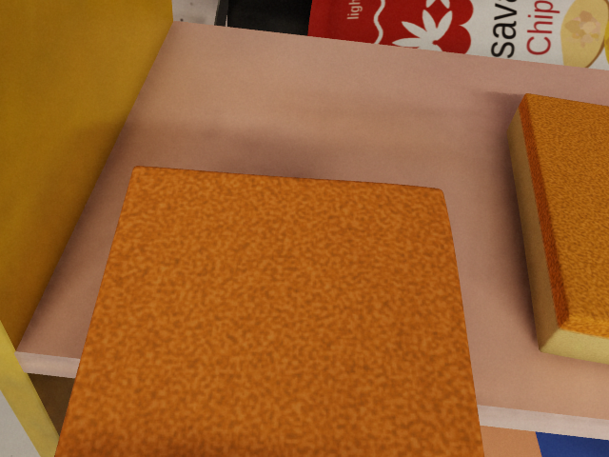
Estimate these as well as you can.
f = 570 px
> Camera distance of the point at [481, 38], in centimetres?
That's 32.8 centimetres.
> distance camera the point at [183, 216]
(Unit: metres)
0.113 metres from the camera.
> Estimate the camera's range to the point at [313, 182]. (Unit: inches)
It's 4.8 inches away.
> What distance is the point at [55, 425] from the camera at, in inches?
Close to 7.5 inches.
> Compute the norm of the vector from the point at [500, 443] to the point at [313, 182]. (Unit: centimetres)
It's about 28.9 centimetres.
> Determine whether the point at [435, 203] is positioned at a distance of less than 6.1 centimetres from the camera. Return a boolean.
false
